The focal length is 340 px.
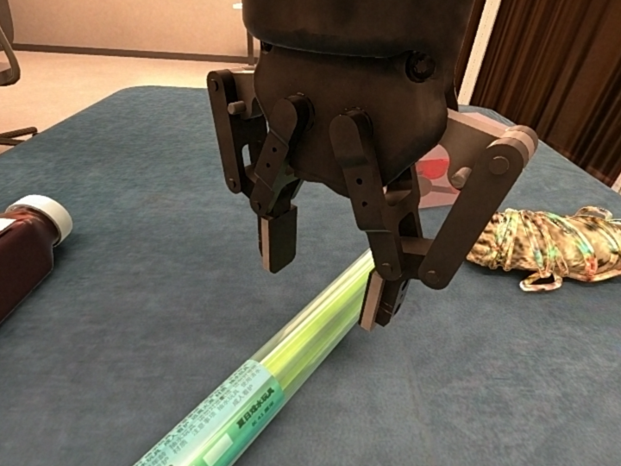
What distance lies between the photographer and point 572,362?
0.21 m

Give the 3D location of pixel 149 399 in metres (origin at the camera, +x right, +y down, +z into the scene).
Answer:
(-0.084, 0.087, 0.179)

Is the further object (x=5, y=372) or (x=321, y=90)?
(x=5, y=372)

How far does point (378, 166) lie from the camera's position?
124mm

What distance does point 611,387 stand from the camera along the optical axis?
7.82 inches

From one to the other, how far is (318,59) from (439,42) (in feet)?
0.14

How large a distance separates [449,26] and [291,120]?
59mm

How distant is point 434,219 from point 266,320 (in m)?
0.20

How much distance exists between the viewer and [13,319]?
0.707ft

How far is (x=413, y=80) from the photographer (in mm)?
107

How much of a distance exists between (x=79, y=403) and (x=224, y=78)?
0.18 meters

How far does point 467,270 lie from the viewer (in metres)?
0.28

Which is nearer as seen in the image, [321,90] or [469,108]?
[321,90]

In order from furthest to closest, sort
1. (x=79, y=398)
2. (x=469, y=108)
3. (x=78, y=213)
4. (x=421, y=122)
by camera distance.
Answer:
(x=469, y=108)
(x=78, y=213)
(x=79, y=398)
(x=421, y=122)

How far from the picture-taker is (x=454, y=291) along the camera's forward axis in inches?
10.17

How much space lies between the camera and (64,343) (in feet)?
0.67

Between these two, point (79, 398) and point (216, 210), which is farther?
point (216, 210)

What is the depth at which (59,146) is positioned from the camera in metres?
0.44

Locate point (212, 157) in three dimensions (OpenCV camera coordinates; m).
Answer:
(-0.123, -0.095, 0.436)

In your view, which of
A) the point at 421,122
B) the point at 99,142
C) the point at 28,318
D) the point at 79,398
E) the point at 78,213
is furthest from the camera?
the point at 99,142

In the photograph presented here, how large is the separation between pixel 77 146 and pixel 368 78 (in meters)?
0.46

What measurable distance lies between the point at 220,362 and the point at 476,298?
0.608 ft

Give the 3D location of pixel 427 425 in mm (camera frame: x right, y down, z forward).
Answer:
(60, 99, 175)
